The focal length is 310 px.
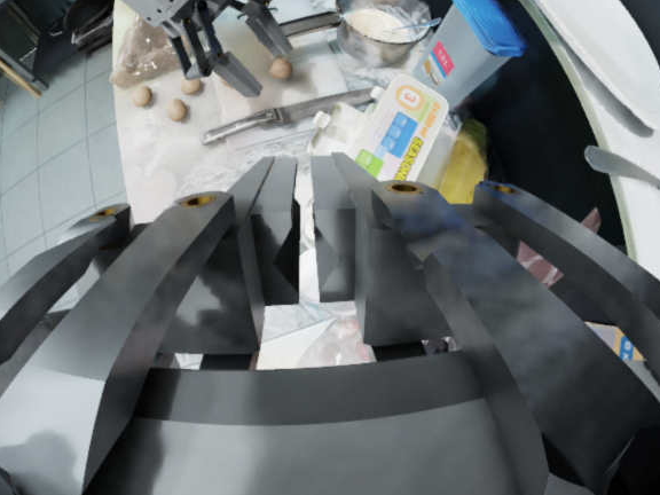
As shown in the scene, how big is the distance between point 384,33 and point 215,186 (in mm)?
371

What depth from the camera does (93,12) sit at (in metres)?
0.957

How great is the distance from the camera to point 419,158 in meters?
0.353

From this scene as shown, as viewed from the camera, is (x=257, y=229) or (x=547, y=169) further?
(x=547, y=169)

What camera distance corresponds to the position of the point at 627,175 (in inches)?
4.87

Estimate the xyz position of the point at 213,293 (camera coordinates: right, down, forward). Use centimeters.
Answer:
(-1.9, 0.7, 4.7)

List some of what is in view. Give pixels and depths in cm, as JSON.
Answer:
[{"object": "kitchen knife", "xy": [214, 134], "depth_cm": 39.4}, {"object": "white plate", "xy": [564, 9], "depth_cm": 12.8}, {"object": "saucepan", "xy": [354, 10], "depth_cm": 42.2}, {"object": "utensil", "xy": [594, 154], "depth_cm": 12.4}, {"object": "container", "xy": [453, 70], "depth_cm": 36.0}]

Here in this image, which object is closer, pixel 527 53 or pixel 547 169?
pixel 527 53

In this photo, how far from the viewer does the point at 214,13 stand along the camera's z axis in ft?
0.650

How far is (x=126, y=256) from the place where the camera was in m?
0.029

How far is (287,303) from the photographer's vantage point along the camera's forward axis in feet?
0.212

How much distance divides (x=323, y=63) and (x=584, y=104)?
1.321ft

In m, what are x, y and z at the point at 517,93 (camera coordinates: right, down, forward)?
(0.283, -0.235, 0.366)

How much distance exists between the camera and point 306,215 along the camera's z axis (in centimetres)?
42.2

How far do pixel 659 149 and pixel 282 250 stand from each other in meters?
0.305

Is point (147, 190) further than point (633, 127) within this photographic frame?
Yes

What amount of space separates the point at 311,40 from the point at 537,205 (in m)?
0.525

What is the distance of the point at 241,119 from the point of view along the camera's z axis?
0.400 meters
